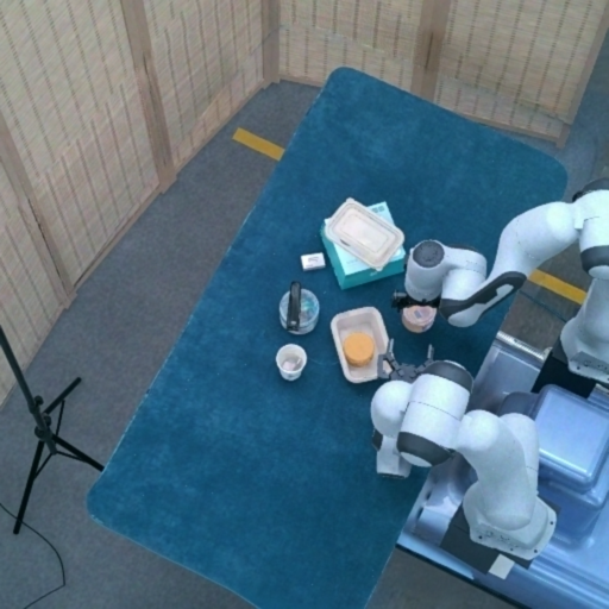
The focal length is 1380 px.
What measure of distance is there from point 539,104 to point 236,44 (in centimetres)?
96.1

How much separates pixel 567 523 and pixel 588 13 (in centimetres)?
139.7

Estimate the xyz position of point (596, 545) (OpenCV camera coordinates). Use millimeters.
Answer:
(769, 634, 3641)

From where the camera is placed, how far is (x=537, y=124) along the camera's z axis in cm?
441.7

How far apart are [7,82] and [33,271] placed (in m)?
0.816

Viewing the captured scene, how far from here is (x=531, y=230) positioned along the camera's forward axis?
9.437ft

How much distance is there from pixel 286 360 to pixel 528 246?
2.610 feet

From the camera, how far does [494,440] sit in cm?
274.2

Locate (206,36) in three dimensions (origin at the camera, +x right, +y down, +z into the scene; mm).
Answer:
(-282, -771, 3972)

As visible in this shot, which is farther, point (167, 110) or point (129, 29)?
point (167, 110)

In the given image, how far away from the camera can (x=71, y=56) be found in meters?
3.404

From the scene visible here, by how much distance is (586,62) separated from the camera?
4019 mm

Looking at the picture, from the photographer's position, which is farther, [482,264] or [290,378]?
[290,378]

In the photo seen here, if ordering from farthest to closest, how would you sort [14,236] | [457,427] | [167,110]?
1. [167,110]
2. [14,236]
3. [457,427]

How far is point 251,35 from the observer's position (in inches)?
166.32

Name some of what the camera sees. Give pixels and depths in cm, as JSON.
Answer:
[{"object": "white cup", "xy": [288, 355], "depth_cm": 342.4}, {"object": "black stapler", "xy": [293, 311], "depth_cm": 337.9}, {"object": "light stand", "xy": [48, 439], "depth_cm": 375.9}]

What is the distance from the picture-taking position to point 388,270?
137.95 inches

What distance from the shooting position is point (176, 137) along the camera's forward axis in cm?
425.9
